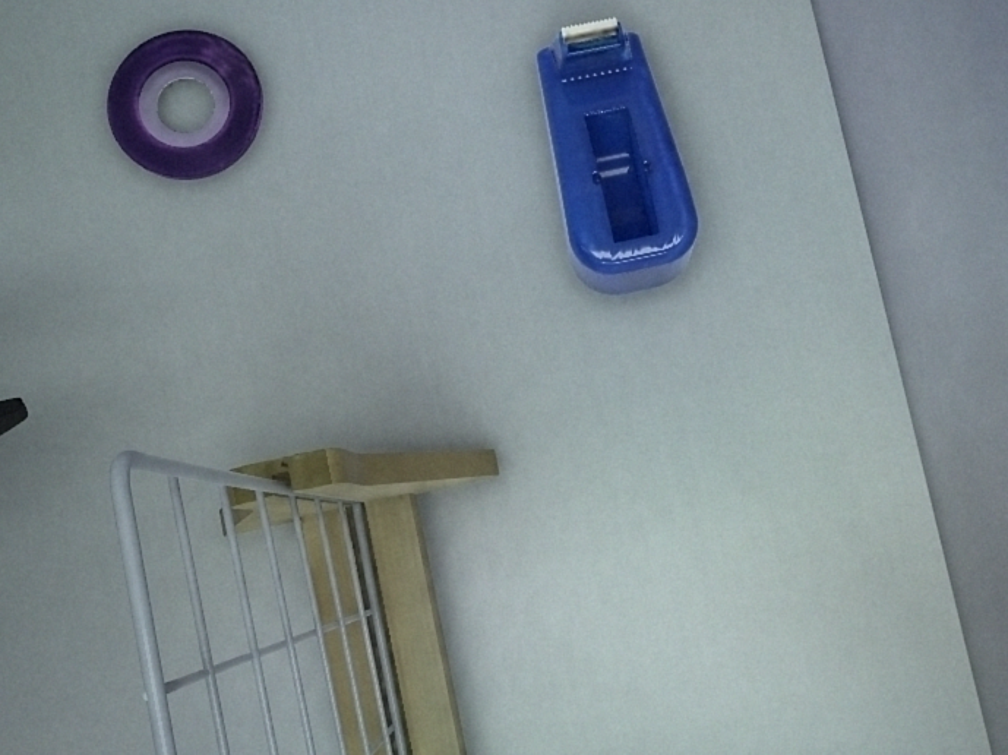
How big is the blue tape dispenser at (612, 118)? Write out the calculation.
Actual size ≈ 12.1 cm
Edge pixels: (596, 21), (642, 290)
Size in pixels = √((642 − 596)² + (290 − 21)²) = 273 px
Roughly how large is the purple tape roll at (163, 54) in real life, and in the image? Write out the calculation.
Actual size ≈ 7.0 cm
Edge pixels: (106, 104), (263, 104)
Size in pixels = 263 − 106 = 157 px
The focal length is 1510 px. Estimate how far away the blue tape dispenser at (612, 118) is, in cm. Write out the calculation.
Distance = focal length × actual size ÷ size in pixels = 1510 × 12.1 ÷ 273 = 66.9 cm
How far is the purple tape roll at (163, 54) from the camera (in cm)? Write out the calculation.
Distance = focal length × actual size ÷ size in pixels = 1510 × 7.0 ÷ 157 = 67.3 cm
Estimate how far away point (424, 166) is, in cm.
70.2
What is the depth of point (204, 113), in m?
0.698
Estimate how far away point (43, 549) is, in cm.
66.6
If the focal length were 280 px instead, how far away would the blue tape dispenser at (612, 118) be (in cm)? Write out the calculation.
Distance = focal length × actual size ÷ size in pixels = 280 × 12.1 ÷ 273 = 12.4 cm
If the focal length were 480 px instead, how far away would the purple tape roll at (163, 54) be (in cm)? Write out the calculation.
Distance = focal length × actual size ÷ size in pixels = 480 × 7.0 ÷ 157 = 21.4 cm
